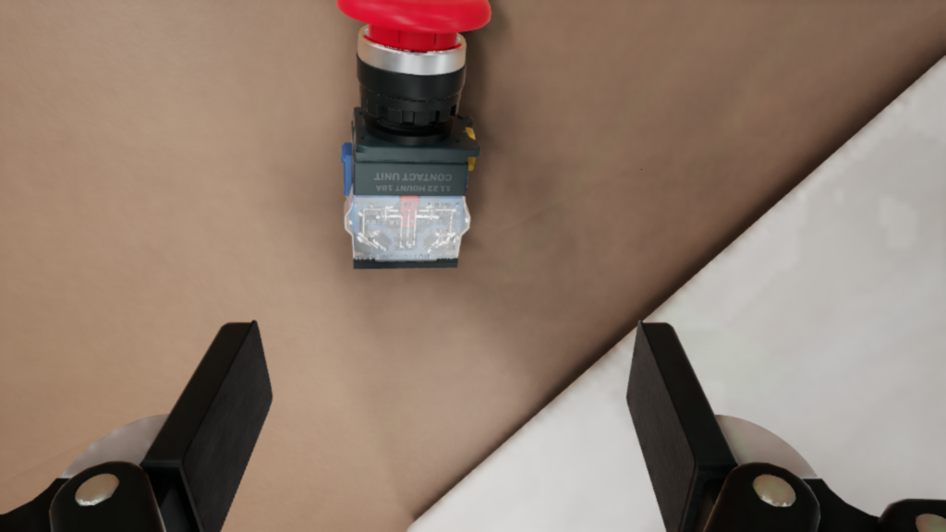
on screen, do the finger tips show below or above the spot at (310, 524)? above
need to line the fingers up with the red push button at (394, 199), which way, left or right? left
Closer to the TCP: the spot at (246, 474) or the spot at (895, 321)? spot at (895, 321)
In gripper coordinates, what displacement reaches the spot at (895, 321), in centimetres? right 12.4; down 2.1; forward 3.4
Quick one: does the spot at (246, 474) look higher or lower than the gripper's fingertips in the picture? lower
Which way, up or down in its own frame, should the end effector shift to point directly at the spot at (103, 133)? up
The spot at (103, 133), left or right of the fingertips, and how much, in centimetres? left 10.4
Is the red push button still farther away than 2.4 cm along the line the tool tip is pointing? yes
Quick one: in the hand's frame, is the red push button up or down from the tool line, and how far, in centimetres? up 0.8
